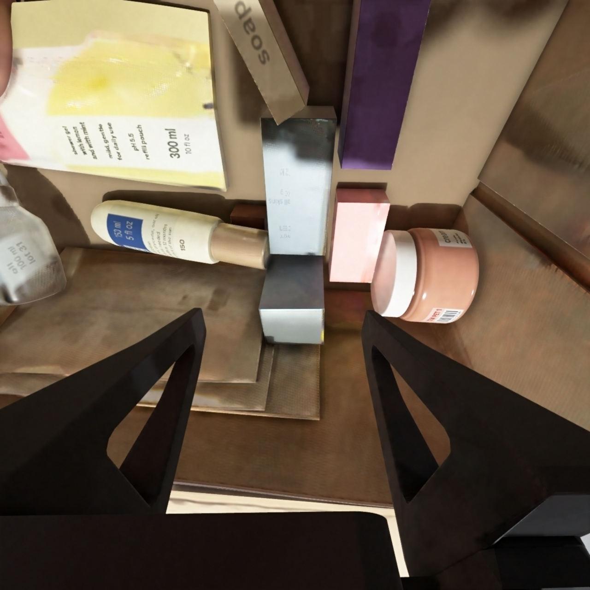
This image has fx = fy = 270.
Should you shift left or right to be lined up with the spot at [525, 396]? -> right
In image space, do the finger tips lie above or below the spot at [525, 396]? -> above
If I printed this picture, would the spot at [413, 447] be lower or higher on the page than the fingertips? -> lower
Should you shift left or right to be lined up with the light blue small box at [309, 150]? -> right
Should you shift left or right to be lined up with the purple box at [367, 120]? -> right
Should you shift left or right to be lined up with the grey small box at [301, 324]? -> right
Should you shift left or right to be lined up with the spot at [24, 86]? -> left
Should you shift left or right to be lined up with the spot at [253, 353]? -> left
